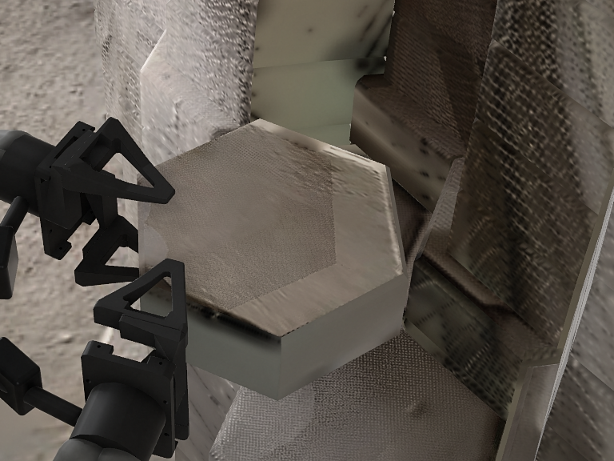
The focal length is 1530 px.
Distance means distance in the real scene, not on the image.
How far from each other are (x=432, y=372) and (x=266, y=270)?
15.2 cm

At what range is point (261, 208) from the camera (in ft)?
3.79

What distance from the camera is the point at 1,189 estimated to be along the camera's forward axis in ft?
3.93

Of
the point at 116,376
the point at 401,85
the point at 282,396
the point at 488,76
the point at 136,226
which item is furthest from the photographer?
the point at 136,226

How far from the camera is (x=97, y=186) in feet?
3.72

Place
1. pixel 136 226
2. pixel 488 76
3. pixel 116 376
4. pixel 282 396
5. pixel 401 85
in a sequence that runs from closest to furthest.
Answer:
pixel 488 76 → pixel 116 376 → pixel 282 396 → pixel 401 85 → pixel 136 226

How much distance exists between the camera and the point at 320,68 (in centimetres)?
125.9

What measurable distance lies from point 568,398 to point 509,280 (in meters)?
0.18

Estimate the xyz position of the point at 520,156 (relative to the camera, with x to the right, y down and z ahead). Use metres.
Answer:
(0.141, -0.049, 1.008)

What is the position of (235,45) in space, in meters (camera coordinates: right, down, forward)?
(-0.058, -0.151, 1.247)

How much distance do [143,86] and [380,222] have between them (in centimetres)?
31.2

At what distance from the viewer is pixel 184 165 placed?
1.18 metres

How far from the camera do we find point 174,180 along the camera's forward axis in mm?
1170

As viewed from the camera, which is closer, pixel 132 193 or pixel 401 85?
pixel 132 193

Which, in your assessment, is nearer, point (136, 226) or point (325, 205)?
point (325, 205)

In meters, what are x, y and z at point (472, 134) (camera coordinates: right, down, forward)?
(0.112, -0.065, 1.035)

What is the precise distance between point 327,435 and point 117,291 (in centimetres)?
18.8

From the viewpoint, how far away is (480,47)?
3.773ft

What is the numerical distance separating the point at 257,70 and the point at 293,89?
0.124ft

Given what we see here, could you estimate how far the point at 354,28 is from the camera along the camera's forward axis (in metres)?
1.23

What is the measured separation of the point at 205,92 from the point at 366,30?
16.7 cm

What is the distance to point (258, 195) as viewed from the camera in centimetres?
116.5

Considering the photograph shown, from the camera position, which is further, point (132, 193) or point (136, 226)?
point (136, 226)
